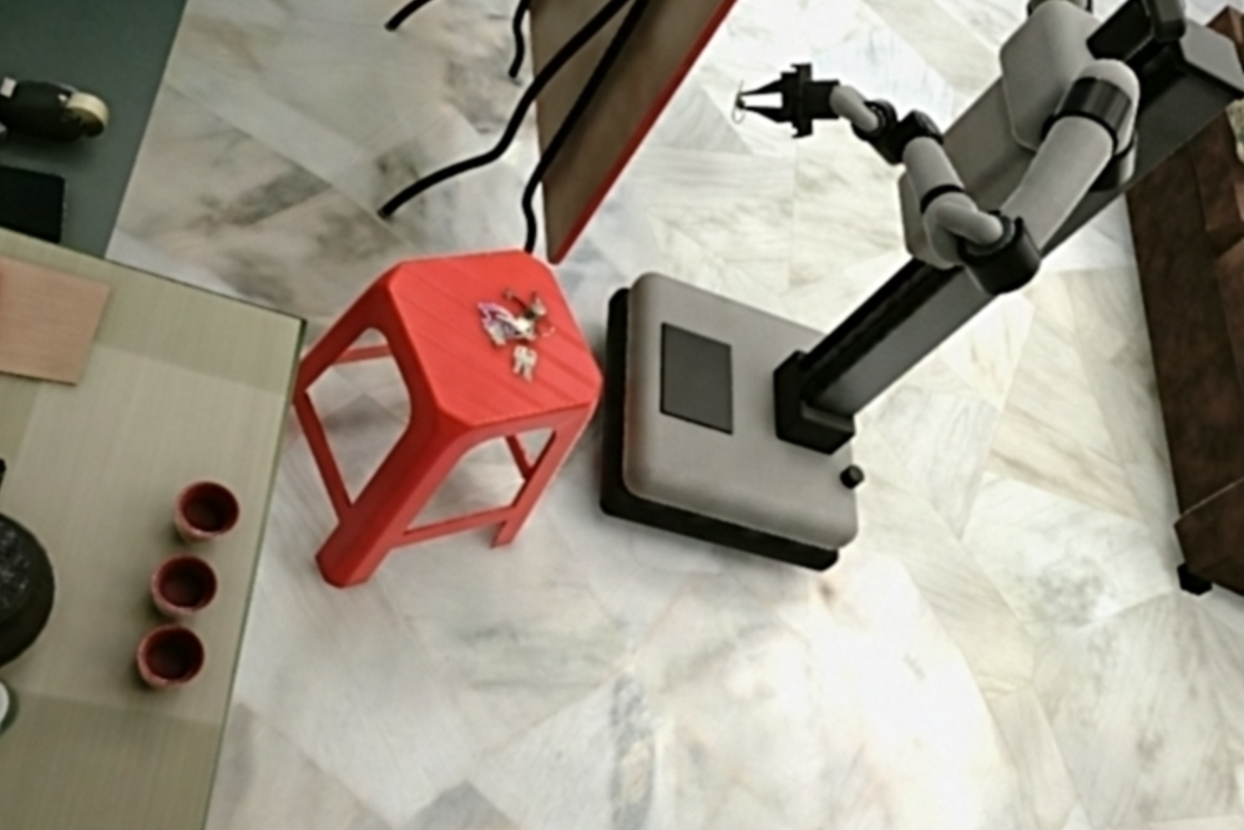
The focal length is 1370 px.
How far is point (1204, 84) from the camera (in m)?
1.869
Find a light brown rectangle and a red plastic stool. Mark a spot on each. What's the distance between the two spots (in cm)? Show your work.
Light brown rectangle: pixel (49, 339), depth ~ 112.4 cm
Red plastic stool: pixel (448, 296), depth ~ 197.8 cm
Offset in the image plane ~ 16.2 cm
Depth offset = 197.8 - 112.4 = 85.4 cm
Straight-line distance = sqrt(offset in the image plane**2 + depth offset**2) = sqrt(16.2**2 + 85.4**2) = 86.9 cm
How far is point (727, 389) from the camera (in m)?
2.512
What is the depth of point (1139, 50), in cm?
193.1
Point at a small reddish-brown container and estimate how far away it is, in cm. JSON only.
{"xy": [187, 585], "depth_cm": 107.1}
